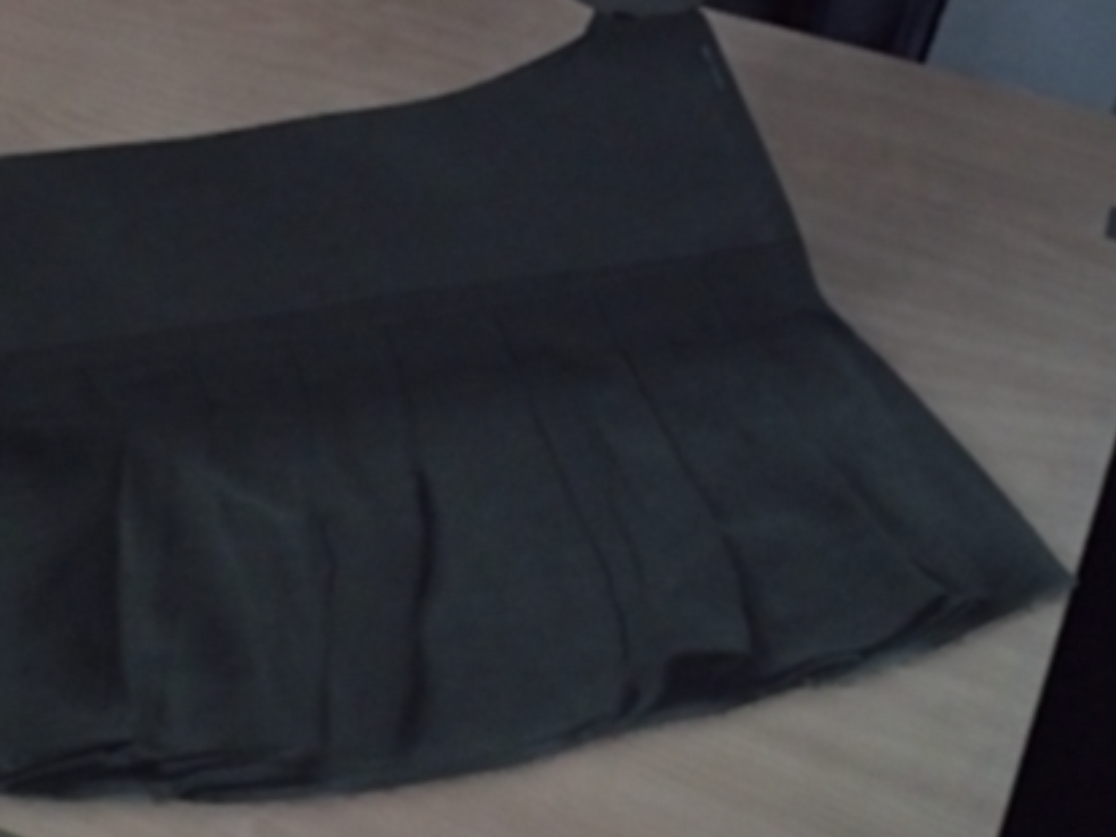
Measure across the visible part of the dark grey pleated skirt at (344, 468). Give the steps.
Physical size ≈ 28.6 cm
Endpoints: (283, 121), (402, 788)
Apparent size = √((402 − 283)² + (788 − 121)²) = 678 px
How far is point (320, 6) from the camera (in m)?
1.119
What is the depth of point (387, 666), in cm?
86.3
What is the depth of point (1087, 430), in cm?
93.4
